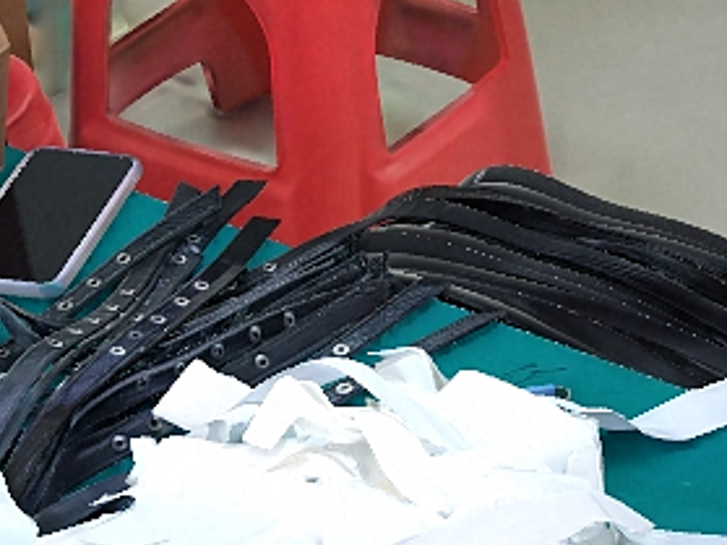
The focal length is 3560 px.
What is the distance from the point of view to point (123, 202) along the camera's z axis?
2.405 m

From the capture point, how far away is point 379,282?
7.509 feet

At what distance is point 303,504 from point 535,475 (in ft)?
0.432

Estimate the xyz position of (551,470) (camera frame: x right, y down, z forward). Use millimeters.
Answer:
(106, 111, 2001)

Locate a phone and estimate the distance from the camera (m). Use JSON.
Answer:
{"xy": [42, 251], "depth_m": 2.339}

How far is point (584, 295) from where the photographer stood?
2.383 meters

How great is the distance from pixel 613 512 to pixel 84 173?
62.3 centimetres

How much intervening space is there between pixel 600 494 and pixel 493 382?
0.519 ft

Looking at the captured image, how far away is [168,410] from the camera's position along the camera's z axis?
215.9 cm

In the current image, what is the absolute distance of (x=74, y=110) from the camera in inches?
141.50

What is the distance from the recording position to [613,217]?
247.1cm

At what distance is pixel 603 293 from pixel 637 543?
0.398 meters

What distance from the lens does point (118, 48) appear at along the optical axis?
3673mm

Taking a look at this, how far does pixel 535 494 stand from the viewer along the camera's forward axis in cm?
196.3

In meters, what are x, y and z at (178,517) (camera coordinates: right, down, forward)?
(-0.102, 0.135, 1.970)
